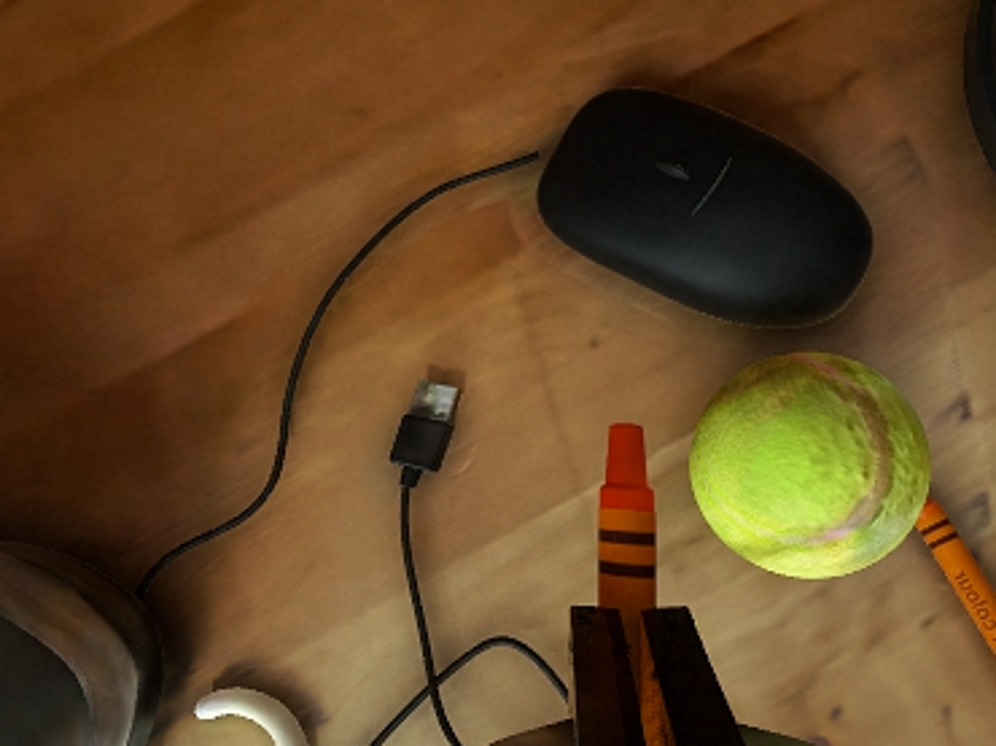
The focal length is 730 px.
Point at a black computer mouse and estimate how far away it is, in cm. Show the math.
Location: (636, 203)
Endpoints: (561, 137), (858, 286)
Size in the image = sqrt((858 - 561)^2 + (286 - 137)^2) = 332 px
Physical size: about 10.6 cm
Depth = focal length * physical size / size in the image = 730 * 10.6 / 332 = 23.3 cm
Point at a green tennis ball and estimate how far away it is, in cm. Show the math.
Location: (784, 464)
Endpoints: (689, 465), (930, 465)
Size in the image = 930 - 689 = 241 px
Physical size: about 6.0 cm
Depth = focal length * physical size / size in the image = 730 * 6.0 / 241 = 18.2 cm
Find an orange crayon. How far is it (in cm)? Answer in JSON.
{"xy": [623, 496], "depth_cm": 10.4}
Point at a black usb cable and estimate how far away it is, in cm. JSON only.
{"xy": [421, 440], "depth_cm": 23.8}
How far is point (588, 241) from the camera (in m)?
0.24
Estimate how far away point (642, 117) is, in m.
0.23
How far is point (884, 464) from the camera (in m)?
0.18
